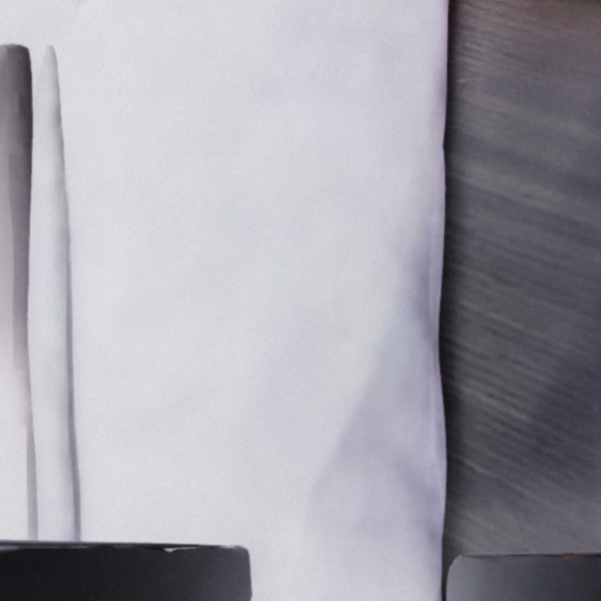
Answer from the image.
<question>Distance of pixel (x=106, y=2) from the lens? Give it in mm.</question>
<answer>133 mm</answer>
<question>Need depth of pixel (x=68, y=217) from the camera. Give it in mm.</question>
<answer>131 mm</answer>
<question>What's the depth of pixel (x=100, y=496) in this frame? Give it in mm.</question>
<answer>119 mm</answer>
